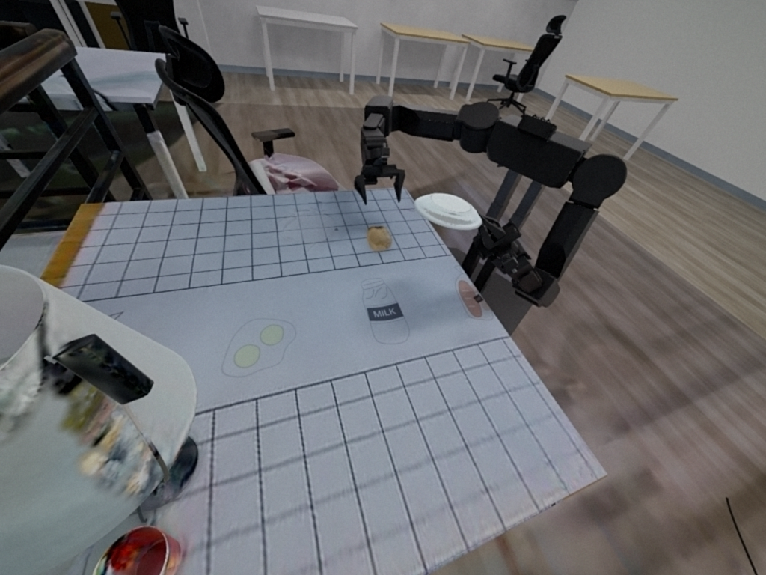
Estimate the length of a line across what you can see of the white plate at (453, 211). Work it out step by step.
Physical size ~ 15.0 cm
Edge pixels: (414, 202), (480, 219)
Size in pixels = sqrt((480 - 414)**2 + (219 - 202)**2) = 68 px
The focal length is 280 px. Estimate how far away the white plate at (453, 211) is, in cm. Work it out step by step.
Distance from the camera = focal length * physical size / size in pixels = 280 * 15.0 / 68 = 61.8 cm
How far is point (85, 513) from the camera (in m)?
0.220
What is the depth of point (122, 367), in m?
0.208
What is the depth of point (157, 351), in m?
0.297
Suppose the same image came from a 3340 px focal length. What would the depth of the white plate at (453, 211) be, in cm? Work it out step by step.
Distance from the camera = focal length * physical size / size in pixels = 3340 * 15.0 / 68 = 736.8 cm
